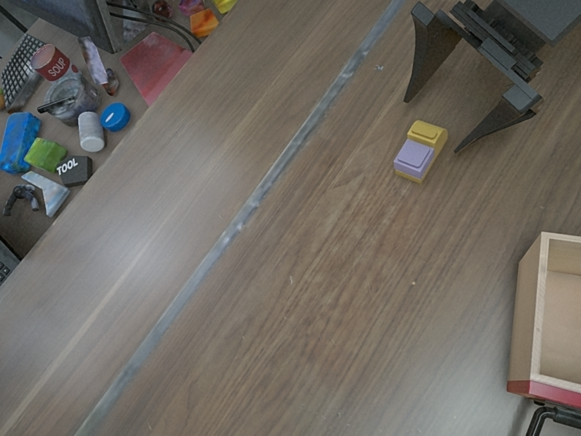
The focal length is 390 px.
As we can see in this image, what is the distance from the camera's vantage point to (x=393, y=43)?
1.735 feet

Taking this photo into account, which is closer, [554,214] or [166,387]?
[554,214]

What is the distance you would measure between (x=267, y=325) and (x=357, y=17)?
1.457 ft

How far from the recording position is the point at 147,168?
1.923 feet

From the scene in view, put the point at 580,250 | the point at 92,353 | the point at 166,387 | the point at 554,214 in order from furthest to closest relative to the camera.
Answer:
the point at 92,353 → the point at 166,387 → the point at 554,214 → the point at 580,250

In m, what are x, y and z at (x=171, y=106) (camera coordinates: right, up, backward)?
(-0.189, 0.176, -0.620)

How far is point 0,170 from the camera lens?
89.2 cm

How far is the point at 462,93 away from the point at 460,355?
0.298 metres

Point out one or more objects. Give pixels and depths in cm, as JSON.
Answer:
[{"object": "dark grey pronged handle", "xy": [8, 209], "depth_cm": 79.7}, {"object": "purple toy brick", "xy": [407, 161], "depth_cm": 42.1}]

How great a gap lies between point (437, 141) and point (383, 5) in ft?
0.861

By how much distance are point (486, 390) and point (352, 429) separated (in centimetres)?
12.8

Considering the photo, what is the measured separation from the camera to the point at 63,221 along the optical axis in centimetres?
60.0

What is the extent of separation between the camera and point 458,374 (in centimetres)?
36.3

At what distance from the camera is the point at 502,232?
0.397 metres

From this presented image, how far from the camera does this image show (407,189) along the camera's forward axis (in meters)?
0.446

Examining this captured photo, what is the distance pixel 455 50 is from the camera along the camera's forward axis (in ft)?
1.621

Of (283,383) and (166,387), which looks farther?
(166,387)

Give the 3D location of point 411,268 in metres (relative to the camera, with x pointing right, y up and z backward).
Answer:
(0.127, -0.053, -0.412)
